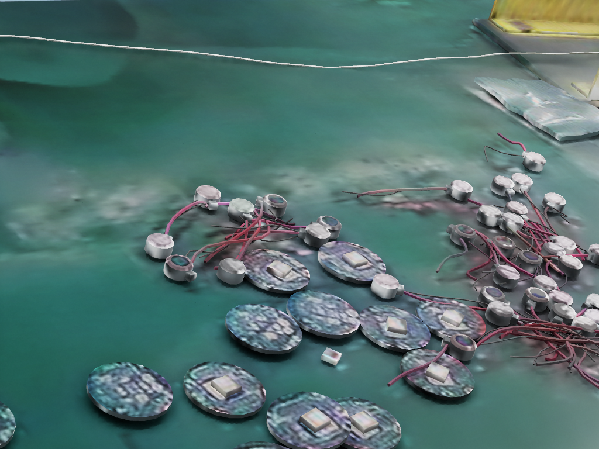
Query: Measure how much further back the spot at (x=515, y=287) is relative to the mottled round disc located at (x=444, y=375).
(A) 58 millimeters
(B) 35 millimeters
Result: A
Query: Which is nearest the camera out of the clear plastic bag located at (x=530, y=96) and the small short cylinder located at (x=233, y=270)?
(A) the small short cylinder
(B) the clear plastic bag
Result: A
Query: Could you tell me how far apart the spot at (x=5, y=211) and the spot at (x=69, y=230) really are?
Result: 19 millimeters
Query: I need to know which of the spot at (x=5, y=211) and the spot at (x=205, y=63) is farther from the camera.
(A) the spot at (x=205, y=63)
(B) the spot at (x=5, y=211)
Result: A
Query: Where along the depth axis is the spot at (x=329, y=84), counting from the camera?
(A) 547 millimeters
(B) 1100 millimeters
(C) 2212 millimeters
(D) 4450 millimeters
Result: A
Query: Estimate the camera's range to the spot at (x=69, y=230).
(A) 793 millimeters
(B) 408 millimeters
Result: B
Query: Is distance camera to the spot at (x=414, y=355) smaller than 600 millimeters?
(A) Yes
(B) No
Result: A
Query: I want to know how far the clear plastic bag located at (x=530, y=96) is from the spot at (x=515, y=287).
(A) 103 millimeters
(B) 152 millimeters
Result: B
